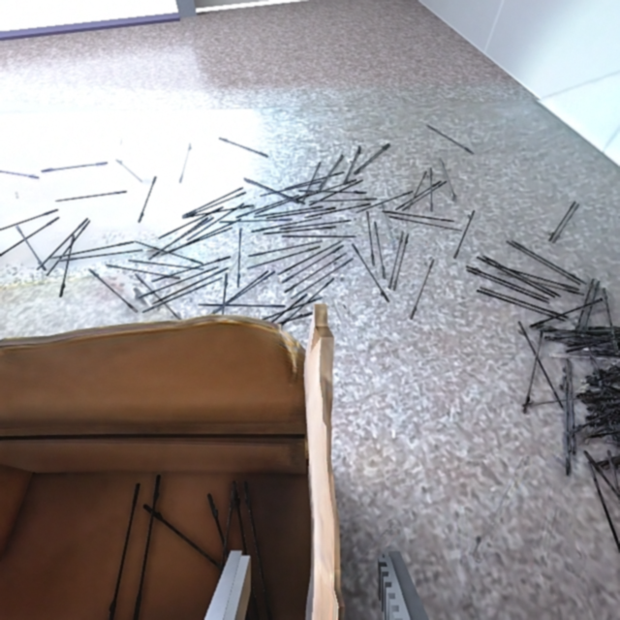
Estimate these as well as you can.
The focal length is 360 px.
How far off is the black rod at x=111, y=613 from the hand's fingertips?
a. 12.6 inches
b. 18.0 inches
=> a
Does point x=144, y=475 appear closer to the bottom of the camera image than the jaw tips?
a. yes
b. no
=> b
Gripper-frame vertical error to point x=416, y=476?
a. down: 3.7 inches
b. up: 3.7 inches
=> a
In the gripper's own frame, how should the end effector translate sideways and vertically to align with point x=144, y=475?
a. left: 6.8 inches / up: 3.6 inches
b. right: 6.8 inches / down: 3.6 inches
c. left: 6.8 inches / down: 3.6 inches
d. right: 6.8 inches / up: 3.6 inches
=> c
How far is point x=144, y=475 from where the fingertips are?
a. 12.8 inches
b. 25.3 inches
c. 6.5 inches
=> a
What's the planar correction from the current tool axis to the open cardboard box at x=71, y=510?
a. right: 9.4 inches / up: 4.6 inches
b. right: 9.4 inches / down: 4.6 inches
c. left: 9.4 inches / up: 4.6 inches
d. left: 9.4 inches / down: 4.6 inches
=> d
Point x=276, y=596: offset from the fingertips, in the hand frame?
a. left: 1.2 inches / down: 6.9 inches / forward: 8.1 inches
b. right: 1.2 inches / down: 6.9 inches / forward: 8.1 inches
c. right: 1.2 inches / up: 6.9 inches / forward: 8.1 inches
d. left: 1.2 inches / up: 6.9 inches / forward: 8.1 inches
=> a
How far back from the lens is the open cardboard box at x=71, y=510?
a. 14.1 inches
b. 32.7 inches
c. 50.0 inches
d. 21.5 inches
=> a
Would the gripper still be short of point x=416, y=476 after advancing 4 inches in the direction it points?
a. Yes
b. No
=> a
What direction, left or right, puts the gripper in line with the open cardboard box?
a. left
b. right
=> a
